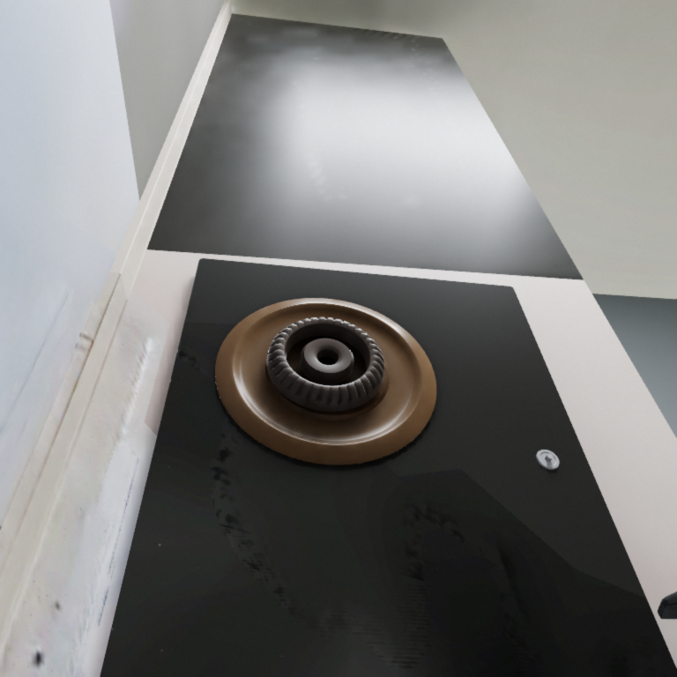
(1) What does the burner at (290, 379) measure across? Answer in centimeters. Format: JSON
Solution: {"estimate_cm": 11.7}
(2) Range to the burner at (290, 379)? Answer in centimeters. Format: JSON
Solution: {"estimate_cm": 51.5}
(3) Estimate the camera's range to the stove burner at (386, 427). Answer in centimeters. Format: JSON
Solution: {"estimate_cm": 51.7}
